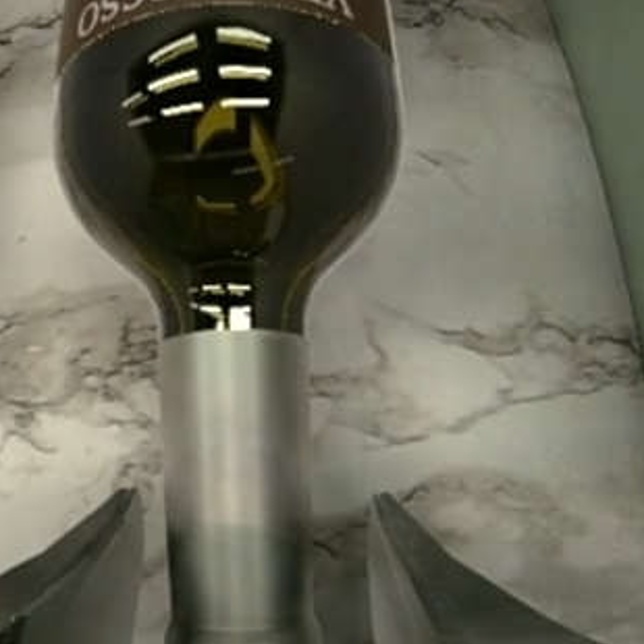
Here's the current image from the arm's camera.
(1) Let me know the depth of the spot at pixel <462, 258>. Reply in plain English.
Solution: Depth: 18.3cm.
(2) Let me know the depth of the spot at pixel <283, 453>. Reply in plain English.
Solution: Depth: 12.2cm.
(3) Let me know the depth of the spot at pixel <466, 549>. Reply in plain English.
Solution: Depth: 16.2cm.
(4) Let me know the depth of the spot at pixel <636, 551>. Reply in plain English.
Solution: Depth: 16.3cm.
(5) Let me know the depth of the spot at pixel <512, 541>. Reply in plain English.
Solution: Depth: 16.3cm.
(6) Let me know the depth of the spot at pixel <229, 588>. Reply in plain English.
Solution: Depth: 11.4cm.
